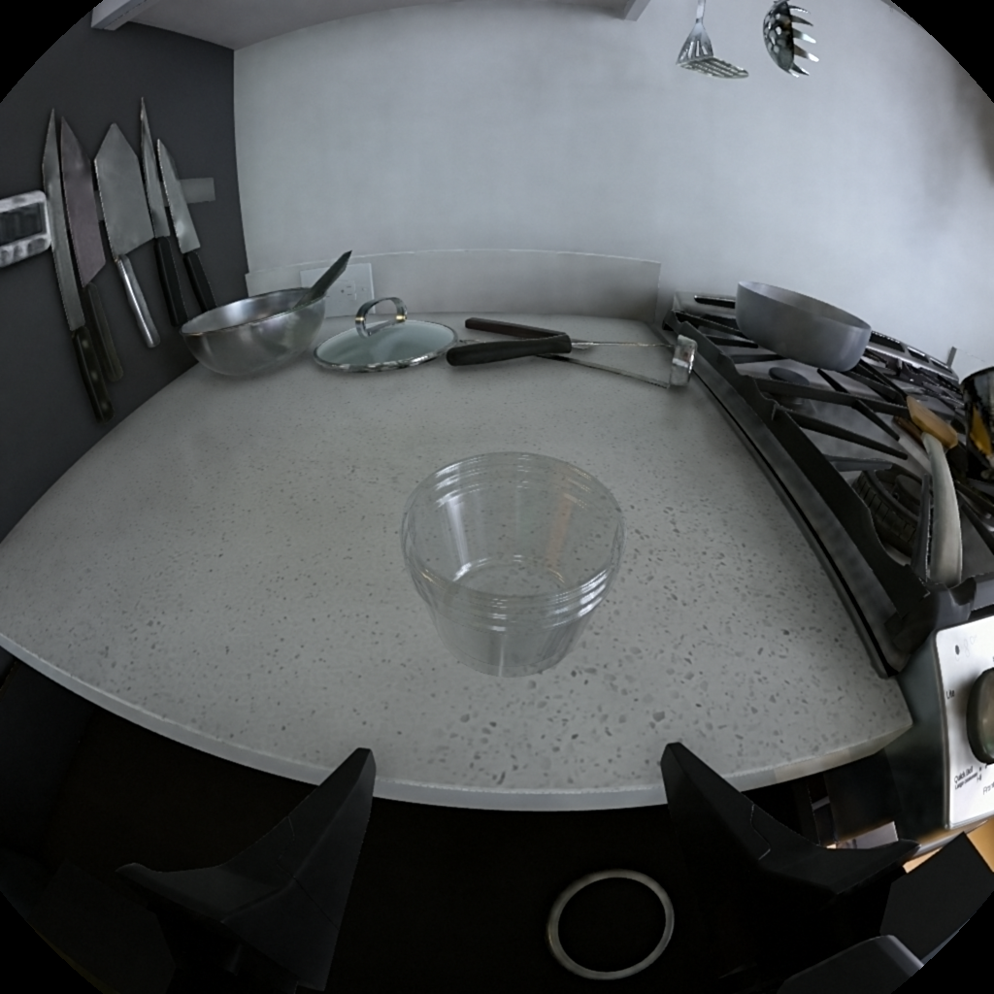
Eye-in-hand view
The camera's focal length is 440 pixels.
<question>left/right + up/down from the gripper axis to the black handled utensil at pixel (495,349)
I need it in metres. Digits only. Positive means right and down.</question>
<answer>(-0.008, -0.131)</answer>
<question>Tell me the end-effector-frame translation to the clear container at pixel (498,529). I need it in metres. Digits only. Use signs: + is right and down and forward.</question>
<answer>(-0.006, -0.032, 0.113)</answer>
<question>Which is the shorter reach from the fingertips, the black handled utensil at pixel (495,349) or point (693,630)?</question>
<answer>point (693,630)</answer>
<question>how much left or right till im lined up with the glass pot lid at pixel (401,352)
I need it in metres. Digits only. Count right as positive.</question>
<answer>-0.108</answer>
